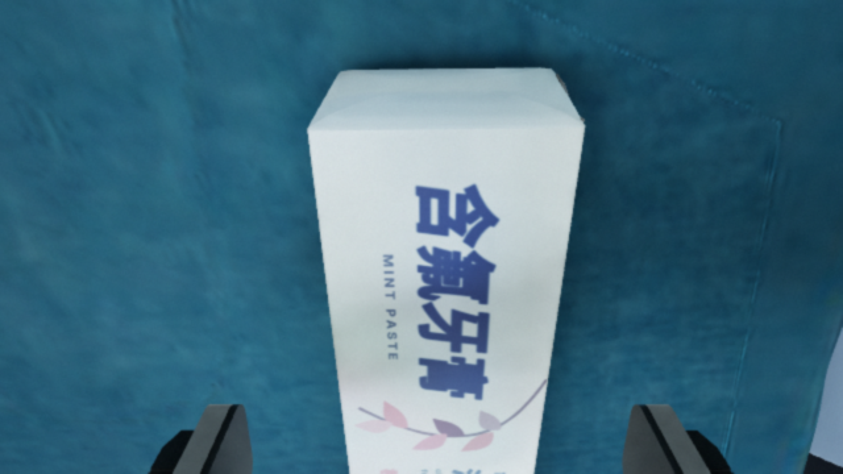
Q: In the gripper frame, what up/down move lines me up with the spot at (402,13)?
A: 8.6 centimeters up
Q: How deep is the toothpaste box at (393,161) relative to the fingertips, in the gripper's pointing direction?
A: 0.7 centimeters
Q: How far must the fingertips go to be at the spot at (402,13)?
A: 9.8 centimeters
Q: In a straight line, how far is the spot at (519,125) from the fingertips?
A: 6.9 centimeters
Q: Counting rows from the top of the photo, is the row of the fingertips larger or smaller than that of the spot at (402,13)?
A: larger
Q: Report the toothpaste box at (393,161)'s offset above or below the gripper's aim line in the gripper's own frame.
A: 6.0 centimeters up
